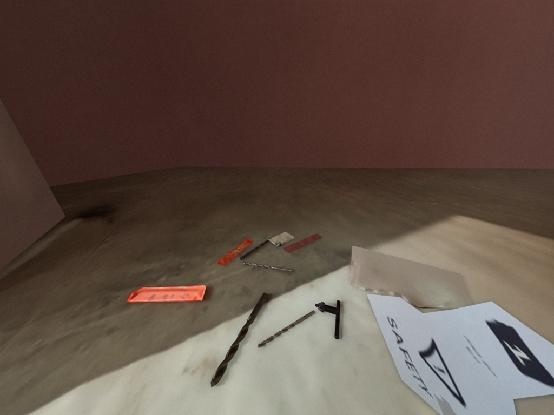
**what is distance of the greyish beige sheet at (435, 286) to the camera
In centimetres, please. Format: JSON**
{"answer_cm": 27.7}

**what is distance of the black chuck key at (330, 310) to the camera
In centimetres, please. Format: JSON**
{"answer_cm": 23.5}

**what is distance of the orange plastic sleeve at (175, 296) to the camera
In centimetres, please. Format: JSON**
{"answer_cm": 26.8}

**what is distance of the white paper leaflet at (427, 348) to the camera
In centimetres, please. Format: JSON**
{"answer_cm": 19.3}

**what is distance of the orange drill bit packet at (224, 261) to the camera
In centimetres, please. Format: JSON**
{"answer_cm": 35.0}

**what is distance of pixel (495, 405) to the camera
In centimetres, please. Format: JSON**
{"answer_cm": 15.1}

